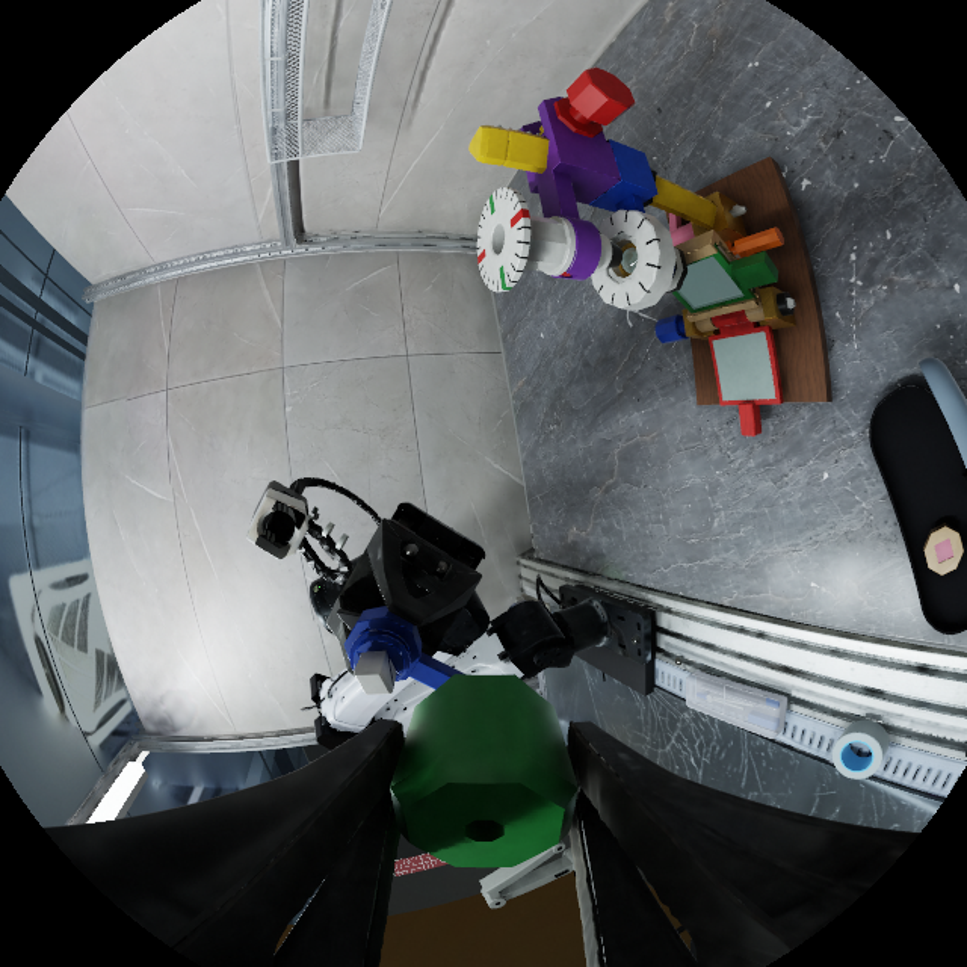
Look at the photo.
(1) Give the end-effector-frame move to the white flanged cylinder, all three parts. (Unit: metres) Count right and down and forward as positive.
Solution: 0.013, -0.158, 0.096
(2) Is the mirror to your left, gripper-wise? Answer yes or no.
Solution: No
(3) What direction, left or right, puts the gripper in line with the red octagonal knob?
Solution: right
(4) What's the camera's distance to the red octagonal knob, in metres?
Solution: 0.123
